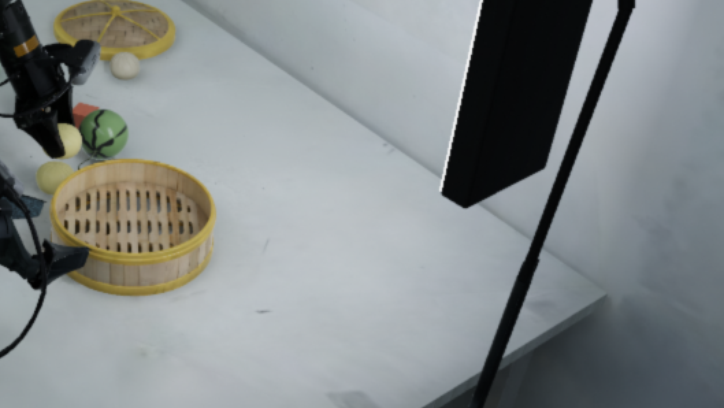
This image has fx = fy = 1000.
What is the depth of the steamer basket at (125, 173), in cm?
129.3
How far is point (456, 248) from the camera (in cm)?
144.5
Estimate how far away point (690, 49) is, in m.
1.201
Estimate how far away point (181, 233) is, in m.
1.400
